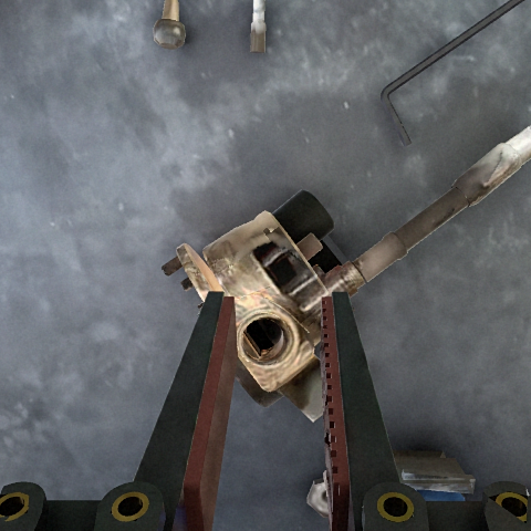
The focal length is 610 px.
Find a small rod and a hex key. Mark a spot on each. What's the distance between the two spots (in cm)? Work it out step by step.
Small rod: pixel (170, 24), depth ≈ 24.2 cm
Hex key: pixel (475, 29), depth ≈ 25.2 cm
Difference in the image plane ≈ 12.3 cm
Depth difference = 25.2 − 24.2 = 1.0 cm
Total distance = √(difference in the image plane² + depth difference²) = √(12.3² + 1.0²) = 12.3 cm
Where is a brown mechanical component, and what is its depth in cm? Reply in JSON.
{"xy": [276, 279], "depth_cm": 21.1}
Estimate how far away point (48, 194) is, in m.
0.261
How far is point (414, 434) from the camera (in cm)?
27.4
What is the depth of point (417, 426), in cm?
27.3
